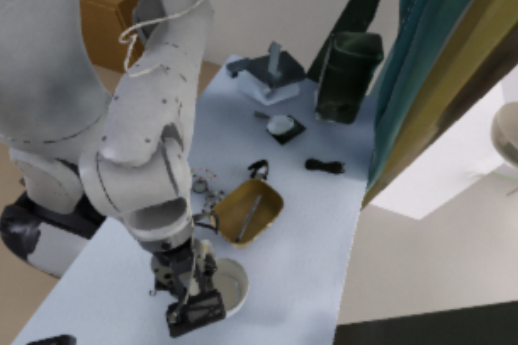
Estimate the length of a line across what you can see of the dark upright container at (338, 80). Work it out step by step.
True span ≈ 13.7 cm
Edges: (323, 69), (369, 83)
Span in pixels = √((369 - 323)² + (83 - 69)²) = 48 px
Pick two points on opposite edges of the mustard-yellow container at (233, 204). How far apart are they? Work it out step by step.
True span ≈ 12.4 cm
Edges: (229, 193), (264, 229)
Span in pixels = √((264 - 229)² + (229 - 193)²) = 50 px
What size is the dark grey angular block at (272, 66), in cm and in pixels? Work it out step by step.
True span ≈ 12.4 cm
Edges: (261, 56), (290, 84)
Span in pixels = √((290 - 261)² + (84 - 56)²) = 40 px
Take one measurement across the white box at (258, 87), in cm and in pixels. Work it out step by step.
True span ≈ 18.4 cm
Edges: (237, 82), (290, 96)
Span in pixels = √((290 - 237)² + (96 - 82)²) = 55 px
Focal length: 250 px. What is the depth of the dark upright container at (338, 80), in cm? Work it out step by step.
Depth = focal length · true span / span in pixels = 250 · 13.7 / 48 = 71.4 cm
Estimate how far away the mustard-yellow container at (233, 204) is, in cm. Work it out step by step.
Depth = focal length · true span / span in pixels = 250 · 12.4 / 50 = 62.0 cm
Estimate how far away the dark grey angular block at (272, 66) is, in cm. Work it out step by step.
Depth = focal length · true span / span in pixels = 250 · 12.4 / 40 = 77.5 cm
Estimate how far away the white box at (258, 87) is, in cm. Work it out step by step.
Depth = focal length · true span / span in pixels = 250 · 18.4 / 55 = 83.6 cm
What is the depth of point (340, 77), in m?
0.708
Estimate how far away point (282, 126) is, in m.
0.757
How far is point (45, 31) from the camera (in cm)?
37.1
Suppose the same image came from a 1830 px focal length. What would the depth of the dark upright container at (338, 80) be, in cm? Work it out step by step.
Depth = focal length · true span / span in pixels = 1830 · 13.7 / 48 = 522.3 cm
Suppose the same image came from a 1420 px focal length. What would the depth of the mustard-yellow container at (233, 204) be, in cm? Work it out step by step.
Depth = focal length · true span / span in pixels = 1420 · 12.4 / 50 = 352.2 cm
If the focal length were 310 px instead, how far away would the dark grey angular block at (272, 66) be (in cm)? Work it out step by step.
Depth = focal length · true span / span in pixels = 310 · 12.4 / 40 = 96.1 cm
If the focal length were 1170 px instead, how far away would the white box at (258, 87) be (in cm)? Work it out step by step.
Depth = focal length · true span / span in pixels = 1170 · 18.4 / 55 = 391.4 cm
